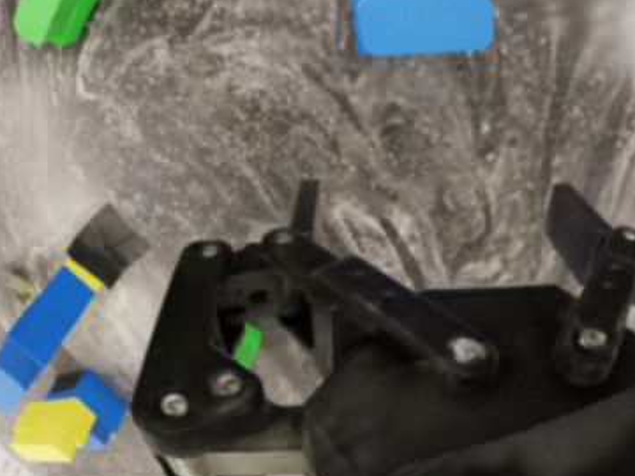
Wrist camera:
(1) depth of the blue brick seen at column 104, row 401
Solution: ~16.0 in
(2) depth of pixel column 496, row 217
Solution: ~11.1 in
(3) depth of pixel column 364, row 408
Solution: ~2.7 in
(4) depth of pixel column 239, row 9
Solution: ~8.8 in
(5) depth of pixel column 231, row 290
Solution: ~4.3 in
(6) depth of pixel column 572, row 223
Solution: ~5.2 in
